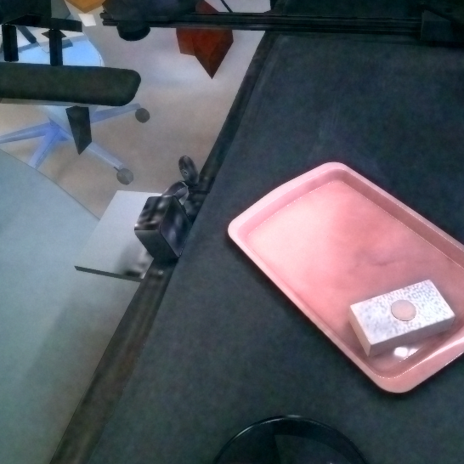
Work out how long the white rectangular block @ 368,319 is. (in mm) Leave out the unit.
74

What is the distance between the camera and the white rectangular block @ 368,319, in mm? Leave out the unit.
353

The white rectangular block @ 368,319 width, in mm? Leave out the unit.
41

